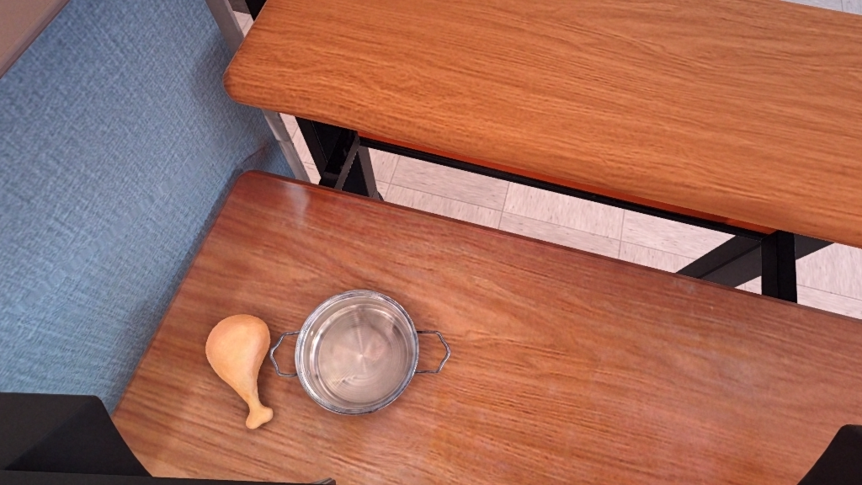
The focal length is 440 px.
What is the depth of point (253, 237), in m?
0.425
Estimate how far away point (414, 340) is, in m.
0.362
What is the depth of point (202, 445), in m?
0.356
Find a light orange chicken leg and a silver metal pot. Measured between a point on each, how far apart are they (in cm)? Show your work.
Light orange chicken leg: pixel (240, 348), depth ≈ 35.2 cm
Silver metal pot: pixel (367, 349), depth ≈ 38.5 cm
Gap across the image ≈ 9.7 cm
Depth gap = 38.5 - 35.2 = 3.3 cm
Straight-line distance = sqrt(gap across the image^2 + depth gap^2) = sqrt(9.7^2 + 3.3^2) = 10.2 cm
